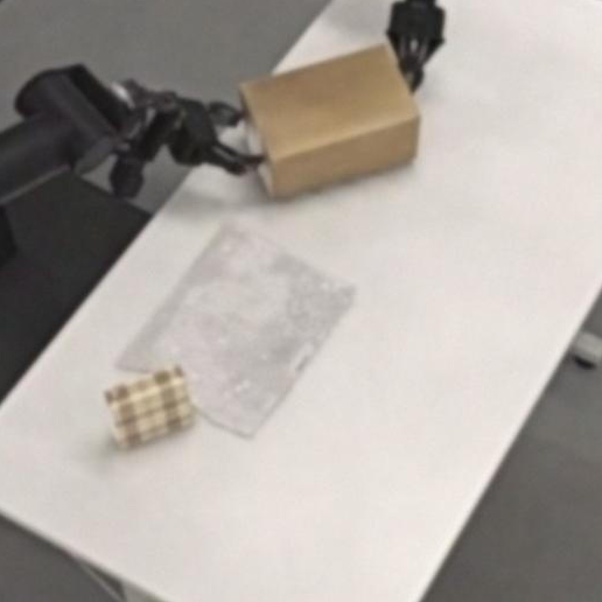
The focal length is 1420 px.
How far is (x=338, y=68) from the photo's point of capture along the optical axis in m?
2.017

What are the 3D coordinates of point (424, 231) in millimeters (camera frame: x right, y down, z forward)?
(174, -97, 2003)

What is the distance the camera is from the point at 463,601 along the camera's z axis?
2525 mm

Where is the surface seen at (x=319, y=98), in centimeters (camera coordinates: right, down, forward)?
(2.6, -28.1, 199.0)

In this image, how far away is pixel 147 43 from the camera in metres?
3.354

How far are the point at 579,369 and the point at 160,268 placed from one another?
3.712 feet

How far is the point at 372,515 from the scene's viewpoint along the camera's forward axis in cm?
175.3

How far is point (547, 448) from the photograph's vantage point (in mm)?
2701

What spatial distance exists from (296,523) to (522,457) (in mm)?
1035

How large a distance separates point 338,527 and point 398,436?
0.150 meters

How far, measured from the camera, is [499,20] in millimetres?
2237

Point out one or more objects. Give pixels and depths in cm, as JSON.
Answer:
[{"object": "beige plaid box", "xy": [146, 404], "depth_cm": 174.7}, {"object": "bubble wrap", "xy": [272, 323], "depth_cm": 191.3}, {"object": "brown cardboard carton", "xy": [380, 118], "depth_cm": 197.1}]

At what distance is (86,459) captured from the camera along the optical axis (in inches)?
71.07

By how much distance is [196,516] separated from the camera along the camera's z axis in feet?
5.762
